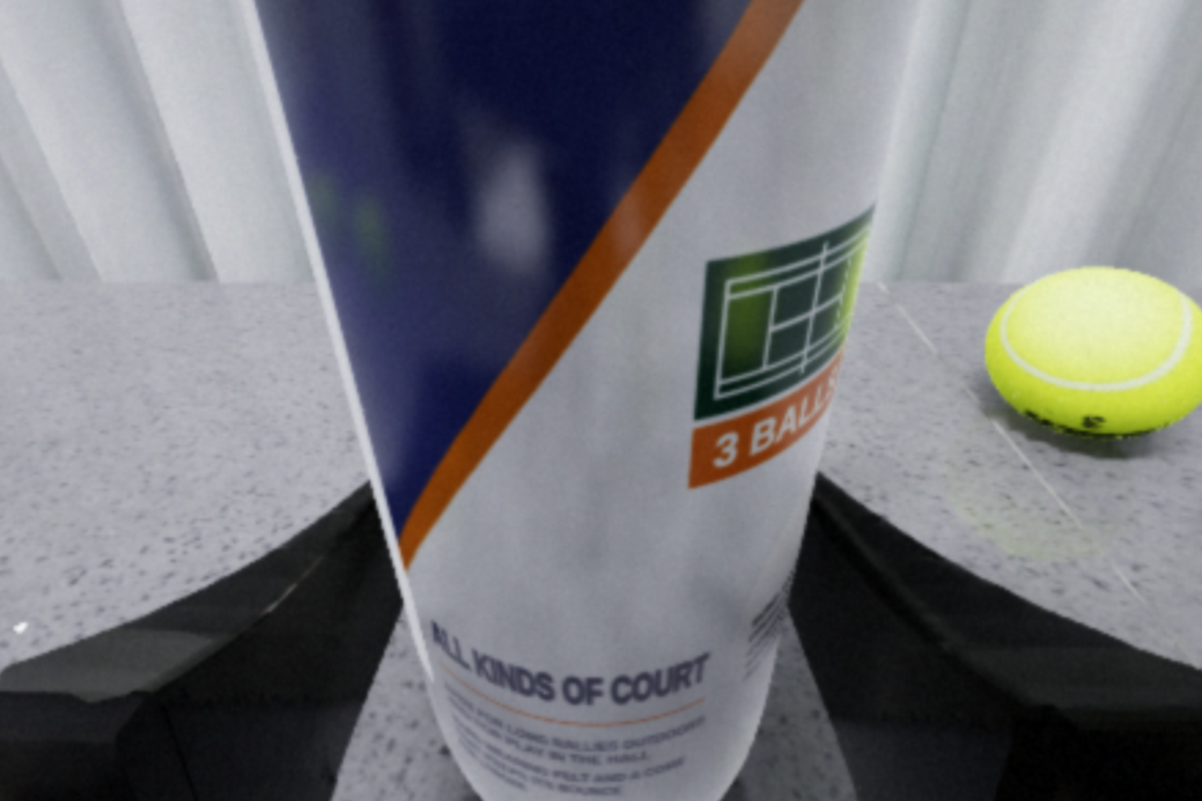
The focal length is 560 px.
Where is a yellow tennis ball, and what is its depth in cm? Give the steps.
Pixel: (1090, 374)
Edge pixels: (1101, 266), (1101, 438)
Size in pixels = 438 - 266 = 172 px
Actual size ≈ 6.4 cm
Depth = focal length * actual size / size in pixels = 560 * 6.4 / 172 = 20.8 cm
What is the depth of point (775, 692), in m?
0.147
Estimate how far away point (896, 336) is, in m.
0.306
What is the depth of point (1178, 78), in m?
0.316
